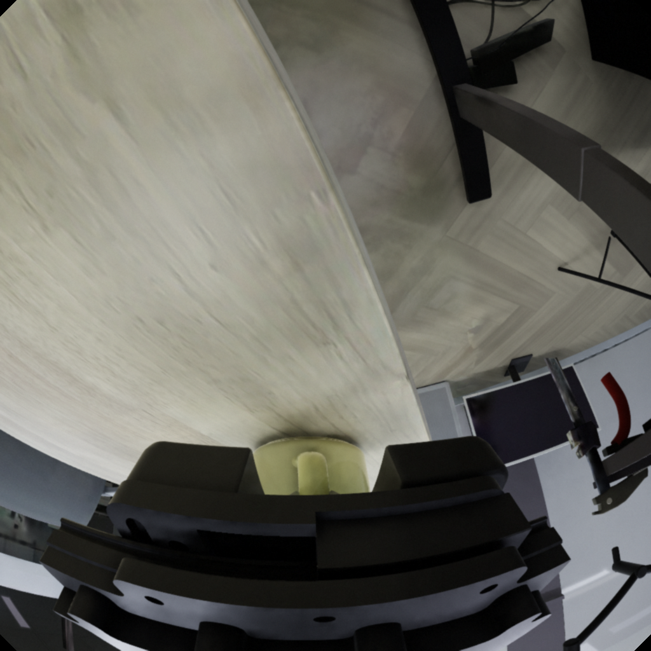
the point at 479,112 camera range (centimeters) = 47
the point at 506,206 camera range (centimeters) = 80
the point at 526,502 camera range (centimeters) = 124
